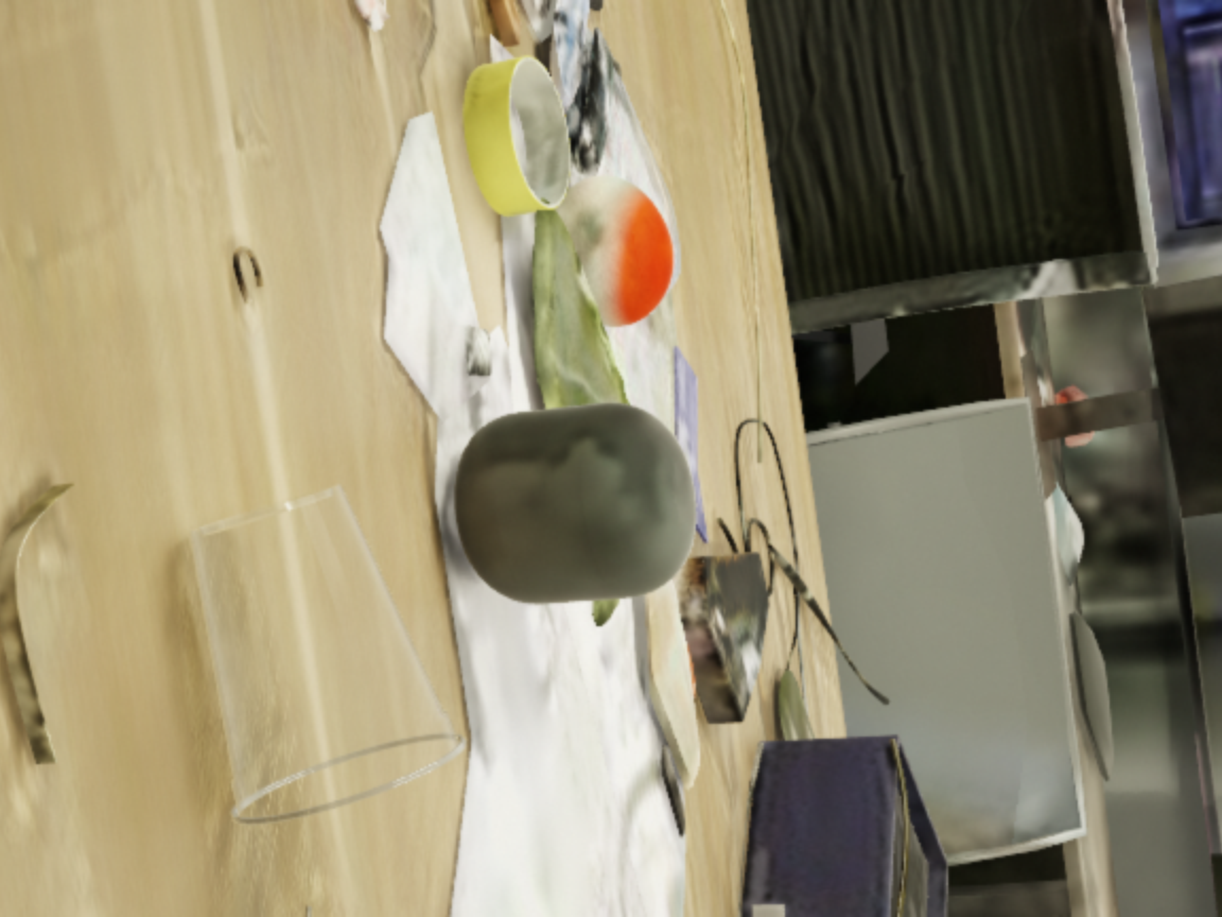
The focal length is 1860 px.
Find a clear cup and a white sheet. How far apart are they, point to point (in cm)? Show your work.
Clear cup: pixel (353, 652), depth ≈ 65.1 cm
White sheet: pixel (410, 236), depth ≈ 89.0 cm
Difference across the image ≈ 17.5 cm
Depth difference = 89.0 - 65.1 = 23.9 cm
Straight-line distance = √(difference across the image² + depth difference²) = √(17.5² + 23.9²) = 29.6 cm
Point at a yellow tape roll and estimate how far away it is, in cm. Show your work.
Location: (548, 126)
Edges: (501, 61), (531, 211)
Span in the image = √((531 - 501)² + (211 - 61)²) = 153 px
Actual span ≈ 8.0 cm
Distance from the camera = focal length × actual span / span in the image = 1860 × 8.0 / 153 = 97.3 cm
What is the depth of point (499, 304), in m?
0.994
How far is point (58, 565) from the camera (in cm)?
60.9
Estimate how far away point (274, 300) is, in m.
0.764
